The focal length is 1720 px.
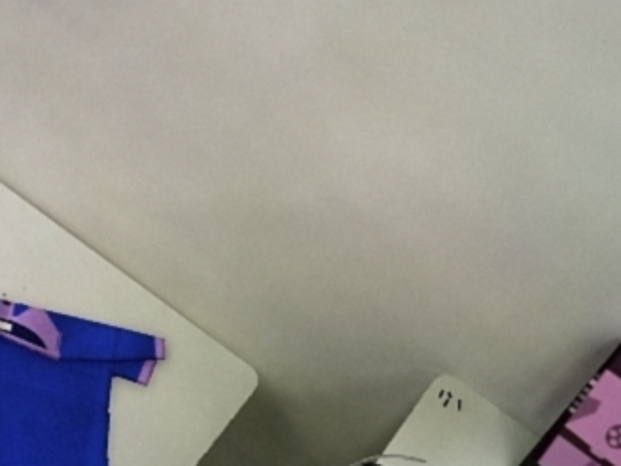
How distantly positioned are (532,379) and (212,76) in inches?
22.34

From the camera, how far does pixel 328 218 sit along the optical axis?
7.395ft

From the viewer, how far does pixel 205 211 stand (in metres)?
2.381

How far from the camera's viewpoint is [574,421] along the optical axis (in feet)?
7.115

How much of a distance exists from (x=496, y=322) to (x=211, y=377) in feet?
1.643

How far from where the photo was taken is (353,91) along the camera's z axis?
2.085 m

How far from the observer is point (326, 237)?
2.280 m

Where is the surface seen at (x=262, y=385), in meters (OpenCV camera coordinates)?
(-0.072, 0.228, 2.569)

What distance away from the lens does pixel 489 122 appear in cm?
199.9

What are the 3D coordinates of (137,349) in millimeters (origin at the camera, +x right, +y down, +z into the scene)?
(-251, 169, 2490)

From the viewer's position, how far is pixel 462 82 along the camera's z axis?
1982mm

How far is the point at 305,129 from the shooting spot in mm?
2171

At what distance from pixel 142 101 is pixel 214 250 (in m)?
0.252

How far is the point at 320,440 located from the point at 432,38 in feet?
2.685

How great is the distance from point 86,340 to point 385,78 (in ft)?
2.237

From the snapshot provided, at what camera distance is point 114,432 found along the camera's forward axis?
241.4 centimetres

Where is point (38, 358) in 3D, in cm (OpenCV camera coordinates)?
(-38.6, 17.9, 243.4)
